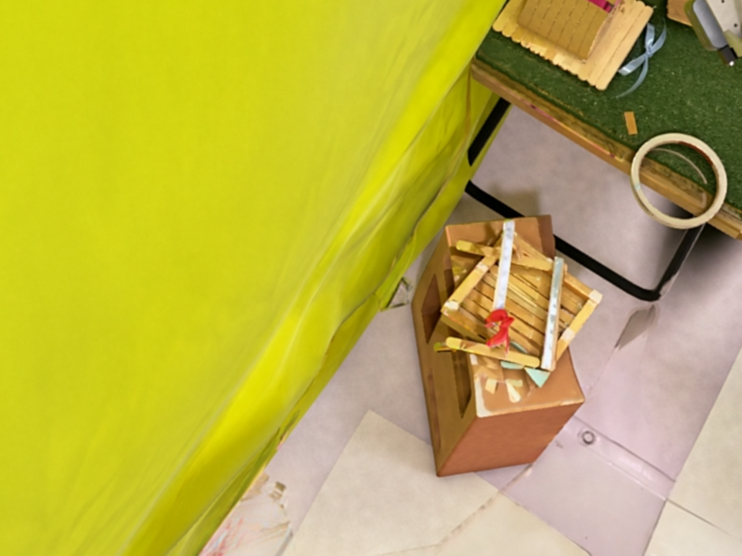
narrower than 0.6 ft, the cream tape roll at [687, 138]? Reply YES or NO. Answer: YES
